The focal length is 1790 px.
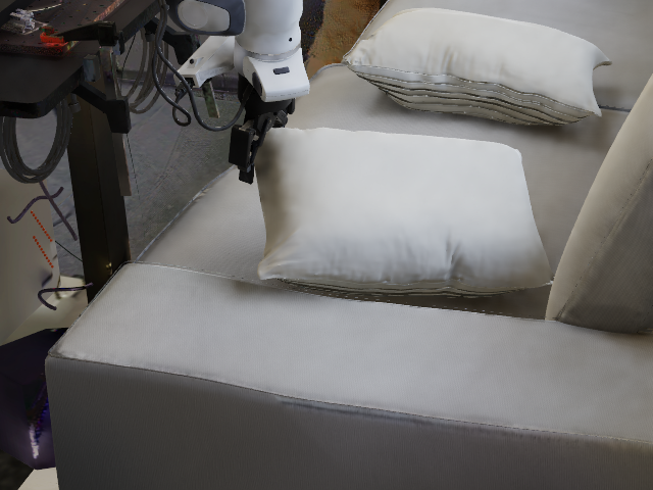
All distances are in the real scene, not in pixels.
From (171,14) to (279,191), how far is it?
27.7cm

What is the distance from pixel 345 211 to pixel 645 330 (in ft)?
1.378

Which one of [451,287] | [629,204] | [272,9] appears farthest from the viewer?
[451,287]

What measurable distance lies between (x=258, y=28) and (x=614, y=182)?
0.497m

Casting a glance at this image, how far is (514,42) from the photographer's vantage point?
115.51 inches

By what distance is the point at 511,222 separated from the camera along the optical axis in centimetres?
242.5

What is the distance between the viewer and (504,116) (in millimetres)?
2945

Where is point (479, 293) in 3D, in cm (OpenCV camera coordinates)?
(20.8, 6.6, 243.1)

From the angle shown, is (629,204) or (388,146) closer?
(629,204)

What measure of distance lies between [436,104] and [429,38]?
111 millimetres

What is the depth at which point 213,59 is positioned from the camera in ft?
7.823

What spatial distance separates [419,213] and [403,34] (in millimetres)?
647

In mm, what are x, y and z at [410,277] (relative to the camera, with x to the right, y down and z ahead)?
(112, 43, 2376)

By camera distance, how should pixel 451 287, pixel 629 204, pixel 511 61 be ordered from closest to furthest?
pixel 629 204, pixel 451 287, pixel 511 61

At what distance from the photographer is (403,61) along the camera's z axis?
2.937 meters

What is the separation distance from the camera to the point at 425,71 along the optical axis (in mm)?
2936

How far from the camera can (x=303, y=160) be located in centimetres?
241.3

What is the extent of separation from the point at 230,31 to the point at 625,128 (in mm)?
537

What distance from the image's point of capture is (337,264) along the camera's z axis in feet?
7.671

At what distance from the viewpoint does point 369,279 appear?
7.734ft

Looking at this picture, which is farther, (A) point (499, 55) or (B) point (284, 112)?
(A) point (499, 55)

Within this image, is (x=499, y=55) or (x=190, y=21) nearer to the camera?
(x=190, y=21)

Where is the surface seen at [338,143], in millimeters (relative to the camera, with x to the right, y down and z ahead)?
(16, -139, 2442)
